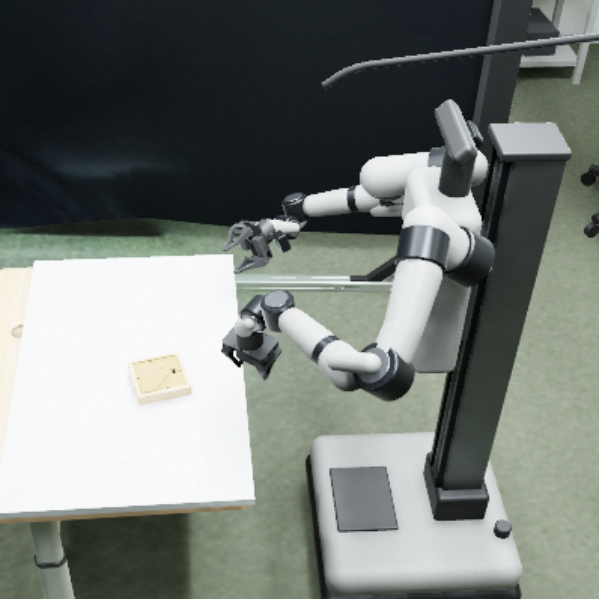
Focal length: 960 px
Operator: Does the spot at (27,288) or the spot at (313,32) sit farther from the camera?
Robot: That's the spot at (313,32).
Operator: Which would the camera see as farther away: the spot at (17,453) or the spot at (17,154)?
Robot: It's the spot at (17,154).
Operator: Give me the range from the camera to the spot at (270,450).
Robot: The depth is 277 cm.
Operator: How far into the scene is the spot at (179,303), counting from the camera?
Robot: 234 cm from the camera.
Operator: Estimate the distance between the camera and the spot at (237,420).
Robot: Somewhere near 205 cm.
